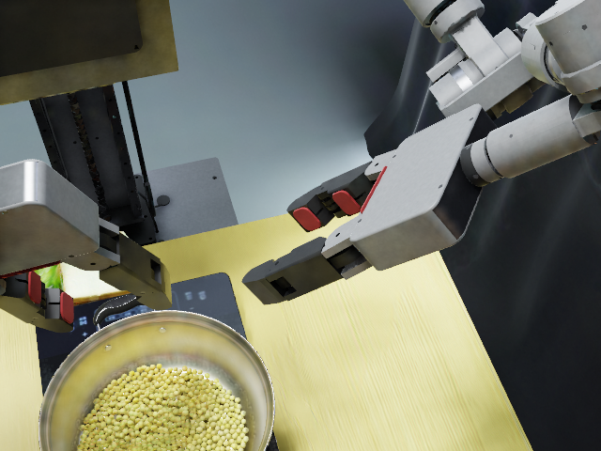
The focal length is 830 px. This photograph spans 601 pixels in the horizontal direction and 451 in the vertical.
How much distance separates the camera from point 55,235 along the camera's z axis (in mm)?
754

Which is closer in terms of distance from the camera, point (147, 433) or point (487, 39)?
point (487, 39)

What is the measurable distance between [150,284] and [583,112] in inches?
18.54

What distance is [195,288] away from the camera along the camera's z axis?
118.0 cm

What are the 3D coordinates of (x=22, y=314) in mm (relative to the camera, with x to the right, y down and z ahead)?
(-309, 98, 919)

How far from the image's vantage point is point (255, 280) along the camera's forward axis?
92.8 cm

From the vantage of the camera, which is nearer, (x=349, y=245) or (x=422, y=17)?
(x=349, y=245)

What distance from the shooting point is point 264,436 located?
96.6 cm

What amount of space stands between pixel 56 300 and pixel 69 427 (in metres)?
0.178

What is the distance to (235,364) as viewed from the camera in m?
1.070

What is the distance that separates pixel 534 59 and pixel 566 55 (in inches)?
5.34

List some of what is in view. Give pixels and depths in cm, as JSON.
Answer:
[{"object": "steel pot", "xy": [115, 344], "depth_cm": 106.3}]

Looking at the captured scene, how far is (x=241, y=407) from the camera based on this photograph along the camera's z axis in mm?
1061

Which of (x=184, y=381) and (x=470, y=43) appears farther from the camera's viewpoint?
(x=184, y=381)

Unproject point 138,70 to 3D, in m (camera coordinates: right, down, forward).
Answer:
(-0.207, -0.198, 1.059)

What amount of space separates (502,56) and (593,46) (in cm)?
26.6

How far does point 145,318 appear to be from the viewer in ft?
3.476

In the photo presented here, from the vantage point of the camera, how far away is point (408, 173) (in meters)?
0.842
